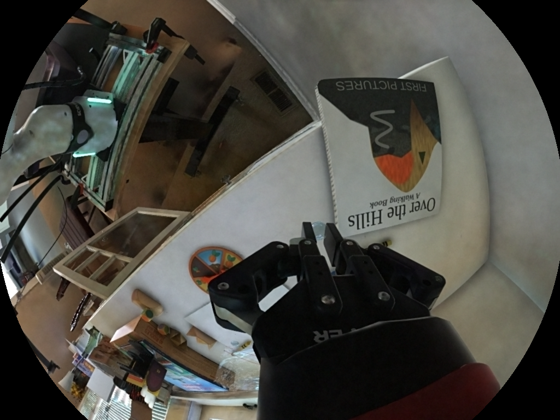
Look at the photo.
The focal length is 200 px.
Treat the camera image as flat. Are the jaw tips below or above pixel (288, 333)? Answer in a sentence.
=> In the camera image, the jaw tips are above pixel (288, 333).
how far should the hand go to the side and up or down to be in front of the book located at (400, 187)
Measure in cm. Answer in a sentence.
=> Depth aside, aligning with the book located at (400, 187) needs a move of 11.2 cm right and 3.3 cm up.
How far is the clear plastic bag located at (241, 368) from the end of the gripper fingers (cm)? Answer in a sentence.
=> The clear plastic bag located at (241, 368) is located 34.9 cm from the end effector's fingertips.
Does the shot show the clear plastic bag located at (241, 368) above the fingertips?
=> Nope.
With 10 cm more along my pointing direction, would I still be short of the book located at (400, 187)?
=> nope
